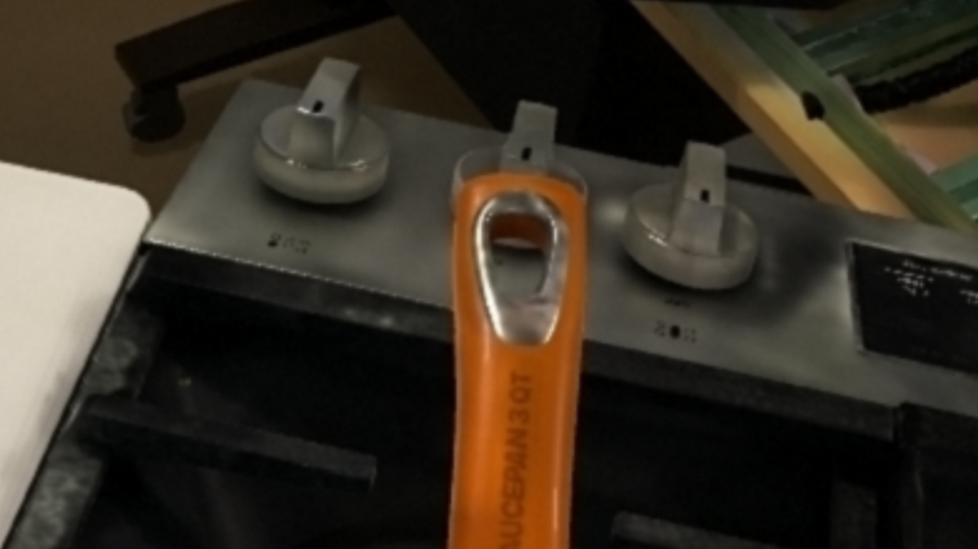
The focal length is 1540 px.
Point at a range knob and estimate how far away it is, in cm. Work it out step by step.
Pixel: (329, 131)
Endpoints: (261, 121), (388, 139)
Size in the image = √((388 - 261)² + (139 - 121)²) = 128 px
True size ≈ 4.9 cm
Depth = focal length · true size / size in the image = 1540 · 4.9 / 128 = 59.0 cm
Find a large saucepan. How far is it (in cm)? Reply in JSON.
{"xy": [535, 367], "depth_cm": 28.9}
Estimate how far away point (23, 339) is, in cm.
52.1
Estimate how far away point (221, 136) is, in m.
0.607
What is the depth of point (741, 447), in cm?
52.5
